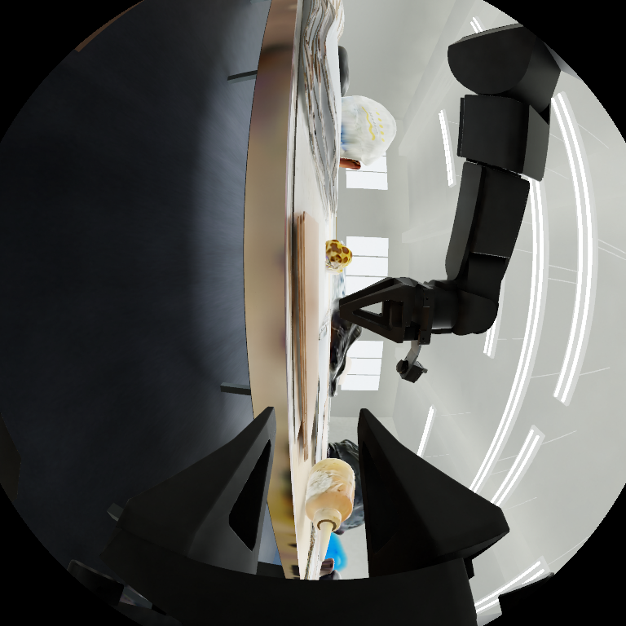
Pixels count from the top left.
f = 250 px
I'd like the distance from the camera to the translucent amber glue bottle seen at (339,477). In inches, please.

10

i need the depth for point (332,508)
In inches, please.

8

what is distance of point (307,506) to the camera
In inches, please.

9

